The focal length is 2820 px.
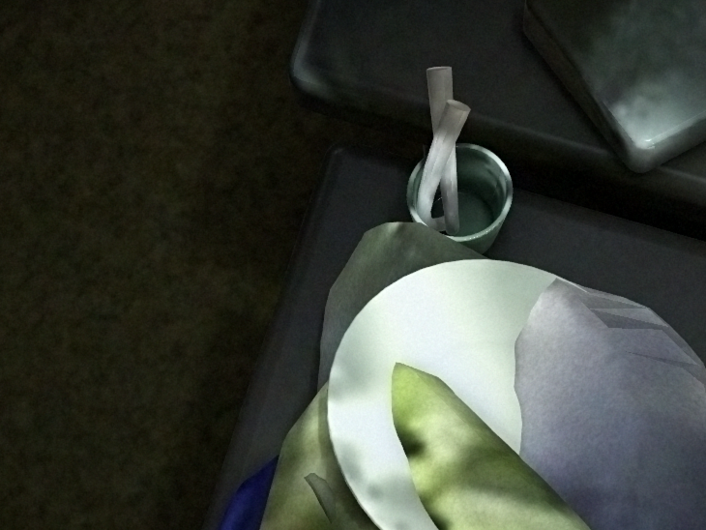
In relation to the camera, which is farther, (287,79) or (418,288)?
(287,79)

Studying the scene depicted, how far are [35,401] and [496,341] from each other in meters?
0.650

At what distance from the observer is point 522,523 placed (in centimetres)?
142.9

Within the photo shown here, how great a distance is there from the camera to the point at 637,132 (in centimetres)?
160.1

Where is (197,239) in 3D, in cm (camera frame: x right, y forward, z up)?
(-11.6, 211.0, 1.9)

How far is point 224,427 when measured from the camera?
81.43 inches

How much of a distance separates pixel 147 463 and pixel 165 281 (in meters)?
0.139

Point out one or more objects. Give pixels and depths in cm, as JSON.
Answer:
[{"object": "plate", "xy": [485, 303], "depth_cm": 151.3}]

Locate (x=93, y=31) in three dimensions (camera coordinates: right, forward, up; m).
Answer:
(-0.199, 2.159, 0.179)

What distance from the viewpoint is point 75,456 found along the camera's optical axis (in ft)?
6.773

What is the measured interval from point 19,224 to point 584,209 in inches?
23.88

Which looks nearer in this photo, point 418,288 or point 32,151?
point 418,288

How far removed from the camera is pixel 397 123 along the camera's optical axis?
5.508 ft

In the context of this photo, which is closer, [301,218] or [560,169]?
[560,169]

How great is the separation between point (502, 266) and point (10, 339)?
66.3 cm

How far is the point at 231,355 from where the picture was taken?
2084mm

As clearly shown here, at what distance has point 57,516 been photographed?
2052 mm

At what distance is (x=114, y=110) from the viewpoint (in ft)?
7.021
